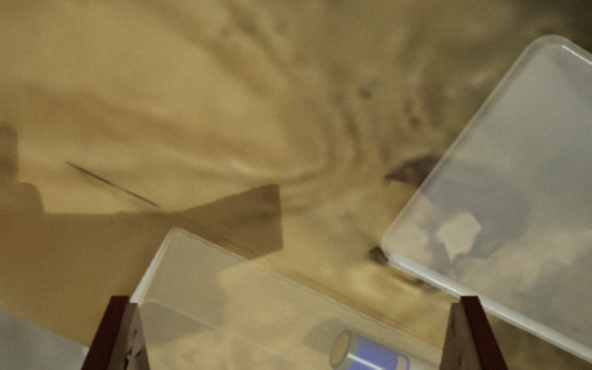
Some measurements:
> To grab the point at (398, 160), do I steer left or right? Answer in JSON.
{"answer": "right"}
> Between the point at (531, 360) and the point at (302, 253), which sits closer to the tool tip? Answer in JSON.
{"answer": "point at (302, 253)"}
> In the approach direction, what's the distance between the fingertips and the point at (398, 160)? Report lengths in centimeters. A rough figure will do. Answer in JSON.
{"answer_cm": 7}
